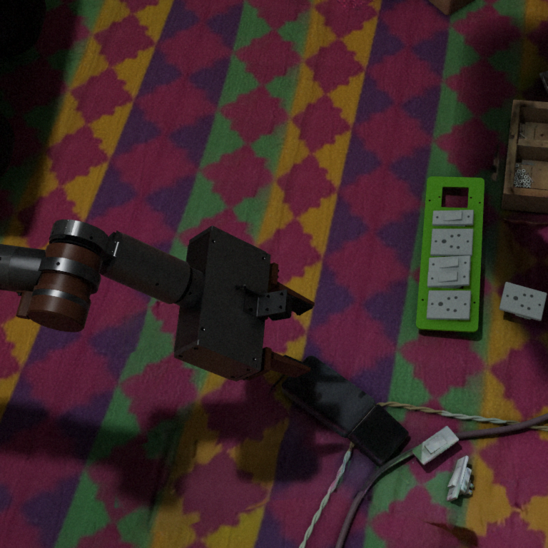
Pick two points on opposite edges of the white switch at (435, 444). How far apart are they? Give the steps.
Actual size ~ 5.6 cm
Edge pixels: (417, 458), (453, 432)
Size in pixels = sqrt((453 - 417)**2 + (458 - 432)**2) = 44 px
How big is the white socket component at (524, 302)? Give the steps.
Actual size ~ 5.6 cm
Edge pixels: (501, 296), (543, 308)
Size in pixels = sqrt((543 - 501)**2 + (308 - 296)**2) = 44 px
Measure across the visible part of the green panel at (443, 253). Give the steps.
Actual size ~ 8.0 cm
Edge pixels: (421, 252), (481, 255)
Size in pixels = sqrt((481 - 421)**2 + (255 - 252)**2) = 60 px
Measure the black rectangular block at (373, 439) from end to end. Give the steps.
Actual size ~ 5.8 cm
Edge pixels: (362, 452), (394, 418)
Size in pixels = sqrt((394 - 362)**2 + (452 - 418)**2) = 47 px
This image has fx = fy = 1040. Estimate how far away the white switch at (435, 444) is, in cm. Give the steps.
Depth = focal length * actual size / size in pixels = 1040 * 5.6 / 44 = 132.4 cm
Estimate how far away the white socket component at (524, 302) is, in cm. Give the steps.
Depth = focal length * actual size / size in pixels = 1040 * 5.6 / 44 = 132.4 cm
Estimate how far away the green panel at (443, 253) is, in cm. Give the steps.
Depth = focal length * actual size / size in pixels = 1040 * 8.0 / 60 = 138.7 cm
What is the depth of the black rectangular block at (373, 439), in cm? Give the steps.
Depth = focal length * actual size / size in pixels = 1040 * 5.8 / 47 = 128.3 cm
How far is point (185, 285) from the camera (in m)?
1.071
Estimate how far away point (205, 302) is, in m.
1.078
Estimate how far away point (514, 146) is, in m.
1.482
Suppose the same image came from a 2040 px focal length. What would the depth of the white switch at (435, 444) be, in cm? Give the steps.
Depth = focal length * actual size / size in pixels = 2040 * 5.6 / 44 = 259.6 cm
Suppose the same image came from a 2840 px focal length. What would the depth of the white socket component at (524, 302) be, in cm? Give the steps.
Depth = focal length * actual size / size in pixels = 2840 * 5.6 / 44 = 361.5 cm
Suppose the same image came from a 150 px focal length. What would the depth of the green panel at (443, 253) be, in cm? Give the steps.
Depth = focal length * actual size / size in pixels = 150 * 8.0 / 60 = 20.0 cm
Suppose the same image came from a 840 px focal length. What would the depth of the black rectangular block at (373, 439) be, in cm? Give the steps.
Depth = focal length * actual size / size in pixels = 840 * 5.8 / 47 = 103.7 cm
